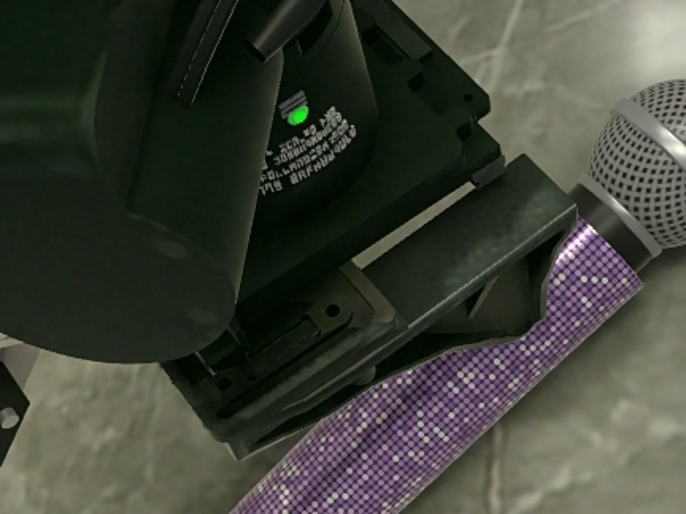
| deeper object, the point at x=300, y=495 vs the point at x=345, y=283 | The point at x=300, y=495 |
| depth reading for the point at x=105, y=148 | 27.1 cm |
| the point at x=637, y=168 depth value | 51.5 cm |
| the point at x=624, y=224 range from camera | 52.0 cm |
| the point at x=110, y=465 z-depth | 58.5 cm |
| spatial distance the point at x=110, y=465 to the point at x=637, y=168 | 20.4 cm |
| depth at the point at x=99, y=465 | 58.6 cm |
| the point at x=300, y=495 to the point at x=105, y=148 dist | 27.1 cm |
